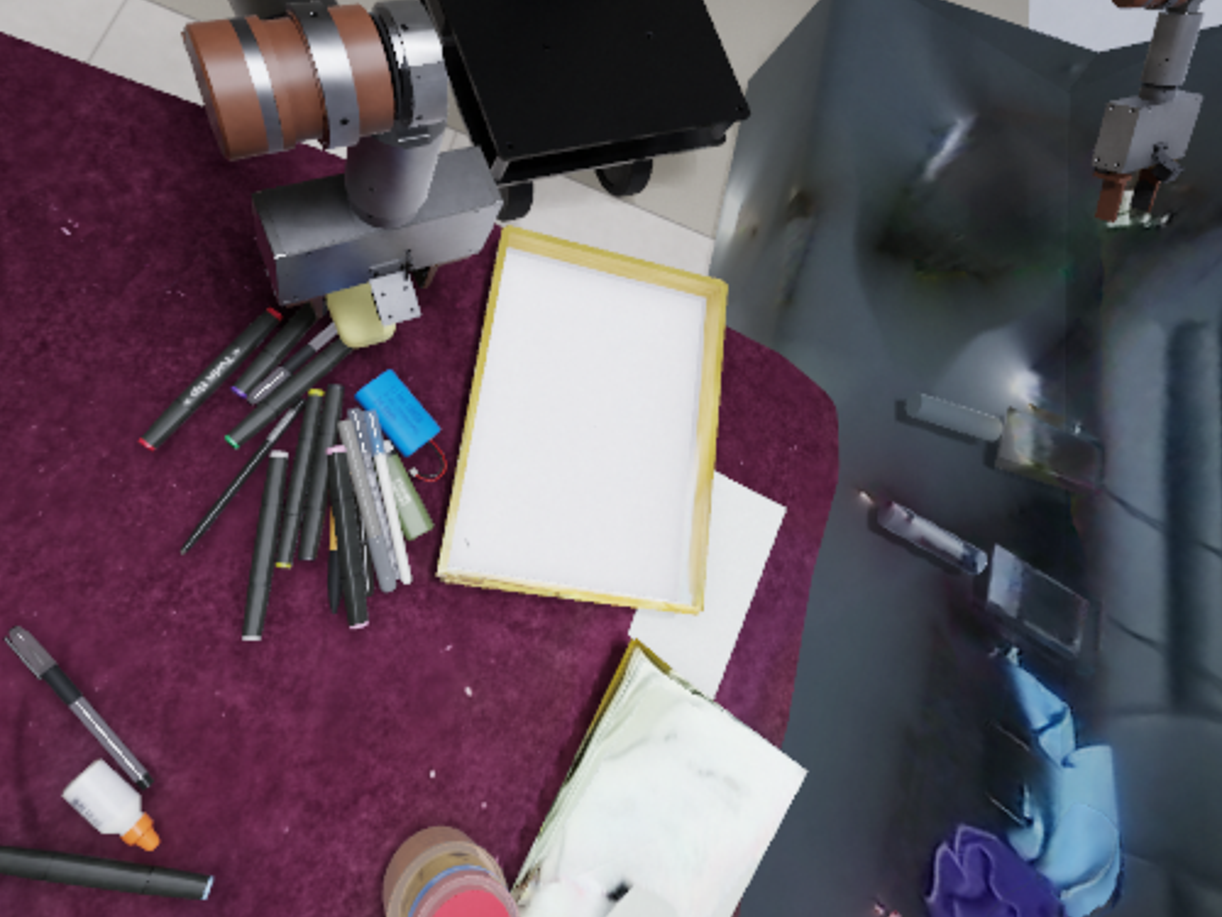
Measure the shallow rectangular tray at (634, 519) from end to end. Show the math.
True span ≈ 31.4 cm
Edges: (569, 598), (615, 252)
Span in the image = √((615 − 569)² + (598 − 252)²) = 349 px
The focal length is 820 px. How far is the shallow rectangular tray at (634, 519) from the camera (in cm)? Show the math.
Distance = focal length × true span ÷ span in the image = 820 × 31.4 ÷ 349 = 73.8 cm
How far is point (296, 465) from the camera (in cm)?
63.7
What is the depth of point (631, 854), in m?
0.602
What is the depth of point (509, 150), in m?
1.213
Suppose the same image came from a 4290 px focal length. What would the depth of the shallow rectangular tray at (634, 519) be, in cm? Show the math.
Distance = focal length × true span ÷ span in the image = 4290 × 31.4 ÷ 349 = 386.0 cm
